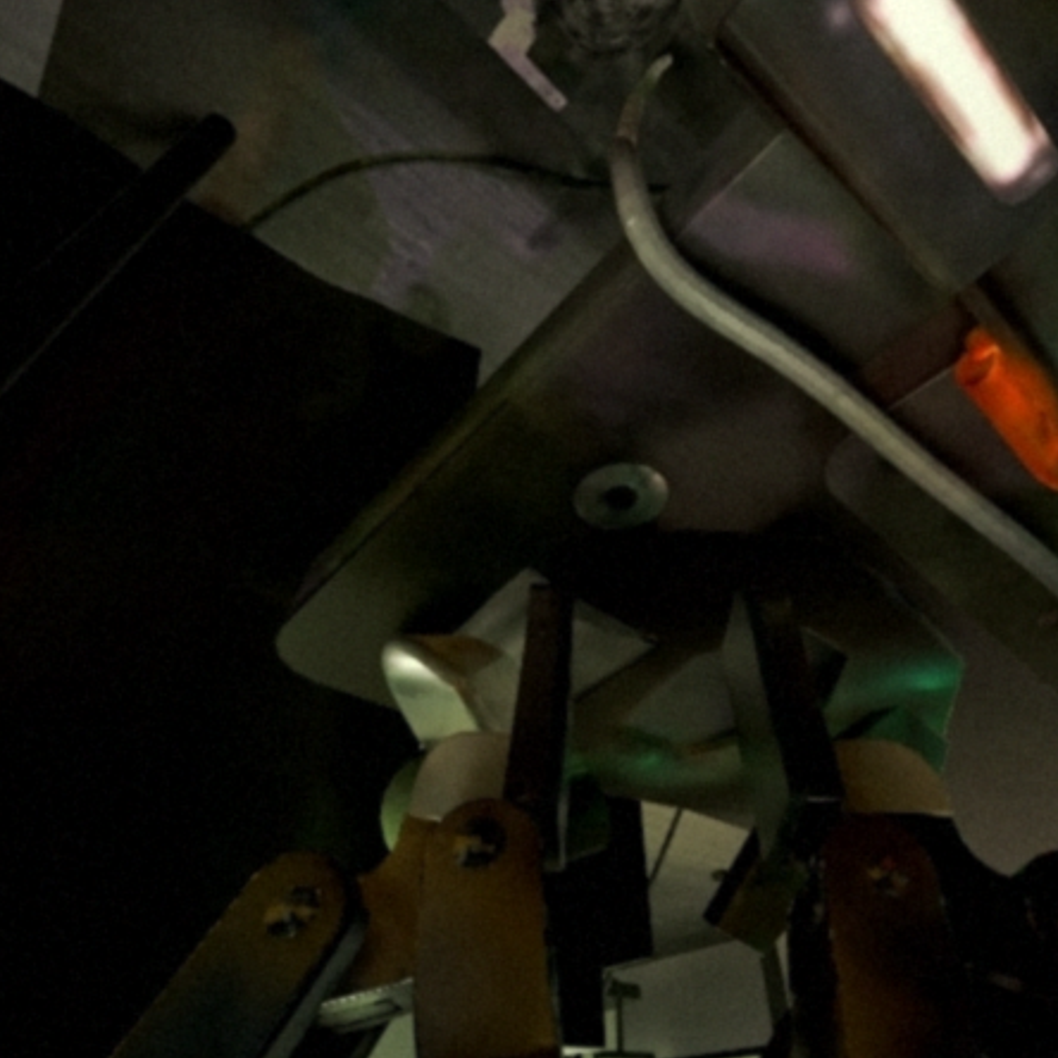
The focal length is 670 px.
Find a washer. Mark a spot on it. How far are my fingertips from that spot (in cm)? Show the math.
Where the fingertips would meet: at (655, 617), depth ≈ 11.4 cm
Washer: at (654, 484), depth ≈ 13.6 cm
Forward = object depth - fingertip depth = 13.6 - 11.4 = 2.2 cm
Right of the fingertips ≈ 0.2 cm
Down from the fingertips ≈ -2.3 cm
Distance = √(forward² + right² + down²) = √(2.2² + 0.2² + (-2.3)²) = 3.2 cm
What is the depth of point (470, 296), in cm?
101.0
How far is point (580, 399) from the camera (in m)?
0.12
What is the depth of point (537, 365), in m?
0.12
